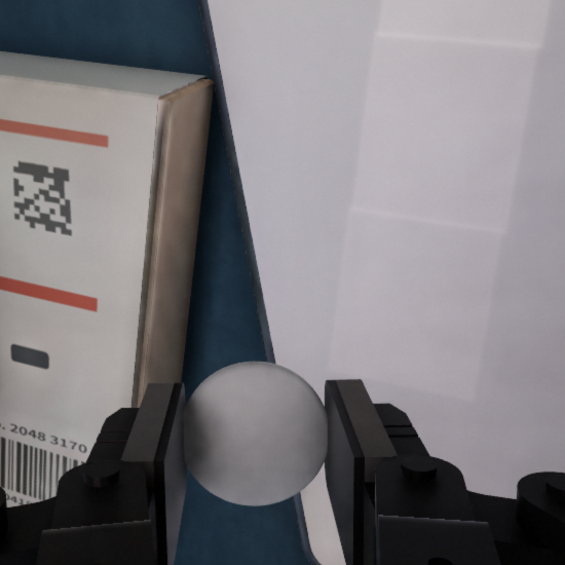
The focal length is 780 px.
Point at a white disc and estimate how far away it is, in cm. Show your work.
Position in the image: (250, 418)
Edges: (255, 361), (255, 506)
Size in pixels = 506 - 361 = 145 px
Real size: about 2.9 cm
Depth = focal length * real size / size in pixels = 780 * 2.9 / 145 = 15.6 cm
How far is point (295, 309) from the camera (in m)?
0.253
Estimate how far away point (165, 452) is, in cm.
11.8
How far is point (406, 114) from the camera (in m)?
0.231
